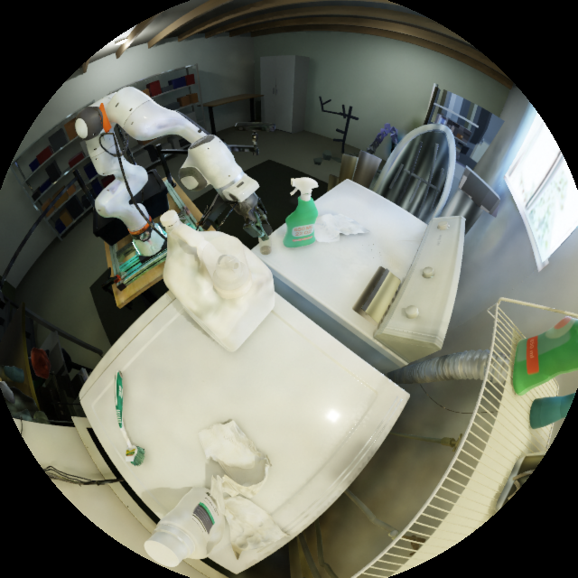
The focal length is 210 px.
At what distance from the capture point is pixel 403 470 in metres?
0.481

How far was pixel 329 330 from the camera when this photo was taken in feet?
2.442

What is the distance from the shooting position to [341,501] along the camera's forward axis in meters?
0.575

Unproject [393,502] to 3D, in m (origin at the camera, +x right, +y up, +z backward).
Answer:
(0.344, -0.705, -0.370)

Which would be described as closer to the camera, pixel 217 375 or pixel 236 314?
pixel 236 314

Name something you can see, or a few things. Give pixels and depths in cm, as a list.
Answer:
- green spray bottle [304, 212]: 62.3 cm
- white bottle [200, 501]: 23.1 cm
- clear dosing cup [222, 267]: 26.5 cm
- crumpled paper towel [229, 451]: 34.3 cm
- white container [199, 294]: 32.2 cm

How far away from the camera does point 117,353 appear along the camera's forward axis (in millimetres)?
430

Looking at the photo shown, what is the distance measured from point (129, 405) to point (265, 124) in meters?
1.084

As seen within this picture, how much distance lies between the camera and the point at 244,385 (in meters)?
0.429

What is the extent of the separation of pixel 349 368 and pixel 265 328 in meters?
0.222

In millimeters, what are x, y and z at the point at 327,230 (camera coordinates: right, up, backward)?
(148, 225, -783)

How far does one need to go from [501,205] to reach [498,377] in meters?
1.434

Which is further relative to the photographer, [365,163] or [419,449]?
[365,163]

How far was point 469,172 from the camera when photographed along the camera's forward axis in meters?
0.806

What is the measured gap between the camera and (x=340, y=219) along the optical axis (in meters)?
0.828

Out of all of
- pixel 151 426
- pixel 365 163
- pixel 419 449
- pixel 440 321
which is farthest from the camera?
pixel 365 163

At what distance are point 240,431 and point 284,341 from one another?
0.231m

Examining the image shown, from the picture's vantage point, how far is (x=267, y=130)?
70.9 centimetres
